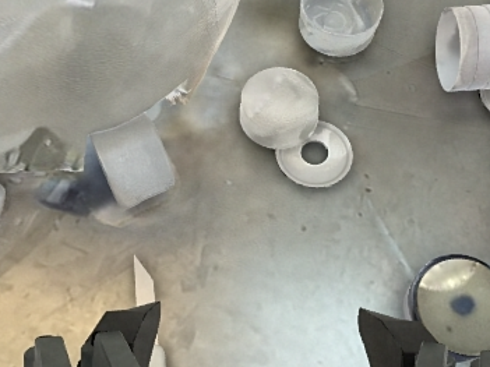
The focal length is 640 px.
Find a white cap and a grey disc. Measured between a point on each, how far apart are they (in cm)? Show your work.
White cap: at (136, 166), depth ≈ 38.4 cm
Grey disc: at (465, 316), depth ≈ 37.0 cm
Offset in the image plane ≈ 21.2 cm
Depth offset = 38.4 - 37.0 = 1.4 cm
Total distance = sqrt(offset in the image plane^2 + depth offset^2) = sqrt(21.2^2 + 1.4^2) = 21.2 cm
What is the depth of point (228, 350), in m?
0.388
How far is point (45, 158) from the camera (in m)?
0.401
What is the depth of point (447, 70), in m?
0.482
